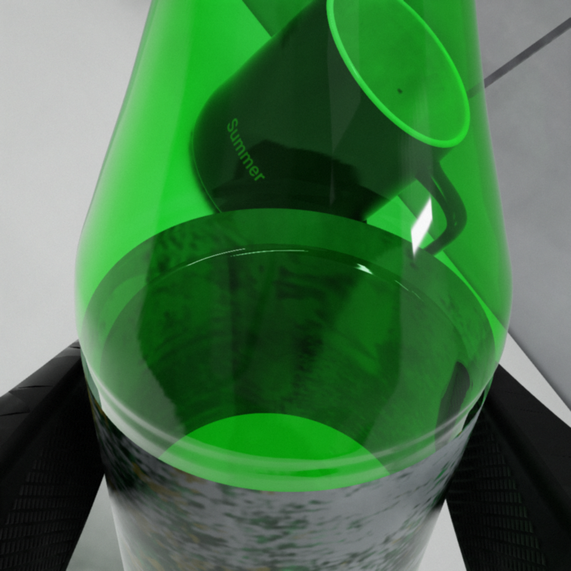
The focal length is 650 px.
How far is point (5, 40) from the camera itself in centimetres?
26.4

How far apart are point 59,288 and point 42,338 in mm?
21

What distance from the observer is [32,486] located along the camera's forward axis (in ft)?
0.280

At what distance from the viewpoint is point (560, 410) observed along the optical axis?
417 millimetres

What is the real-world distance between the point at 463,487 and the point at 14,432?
69 mm

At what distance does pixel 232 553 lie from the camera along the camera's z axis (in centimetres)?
8.6

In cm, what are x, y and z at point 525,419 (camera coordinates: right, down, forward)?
(3.4, 1.9, 9.2)

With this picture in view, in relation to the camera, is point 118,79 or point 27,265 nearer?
point 27,265

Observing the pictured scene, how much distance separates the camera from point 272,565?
87 millimetres

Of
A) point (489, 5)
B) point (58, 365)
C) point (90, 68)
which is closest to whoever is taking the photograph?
point (58, 365)

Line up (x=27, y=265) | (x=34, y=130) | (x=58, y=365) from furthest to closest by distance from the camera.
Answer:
(x=34, y=130)
(x=27, y=265)
(x=58, y=365)

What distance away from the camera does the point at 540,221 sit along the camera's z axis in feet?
1.203

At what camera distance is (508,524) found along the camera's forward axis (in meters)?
0.087

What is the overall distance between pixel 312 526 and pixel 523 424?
0.107ft

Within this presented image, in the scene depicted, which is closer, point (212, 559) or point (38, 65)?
point (212, 559)

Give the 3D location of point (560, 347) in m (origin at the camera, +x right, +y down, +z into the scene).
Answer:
(0.171, 0.038, 0.406)

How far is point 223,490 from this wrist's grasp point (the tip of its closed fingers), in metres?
0.044

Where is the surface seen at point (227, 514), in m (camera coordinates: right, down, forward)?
(-0.007, 0.028, 0.081)

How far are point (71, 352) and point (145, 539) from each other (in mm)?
32

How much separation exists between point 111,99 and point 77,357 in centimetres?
21.0

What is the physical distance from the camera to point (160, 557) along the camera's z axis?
0.095 metres

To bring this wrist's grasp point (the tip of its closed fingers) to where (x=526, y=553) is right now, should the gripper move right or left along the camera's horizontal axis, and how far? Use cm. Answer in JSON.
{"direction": "right", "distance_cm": 3.1}

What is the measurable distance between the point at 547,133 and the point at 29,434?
0.321 metres

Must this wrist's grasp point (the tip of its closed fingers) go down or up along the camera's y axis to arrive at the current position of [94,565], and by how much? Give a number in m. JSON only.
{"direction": "down", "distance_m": 0.070}

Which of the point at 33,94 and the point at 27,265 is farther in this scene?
the point at 33,94

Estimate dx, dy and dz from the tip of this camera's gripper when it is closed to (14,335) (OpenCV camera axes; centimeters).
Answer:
(-8.9, -0.1, 9.7)

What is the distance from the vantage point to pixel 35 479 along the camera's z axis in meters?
0.086
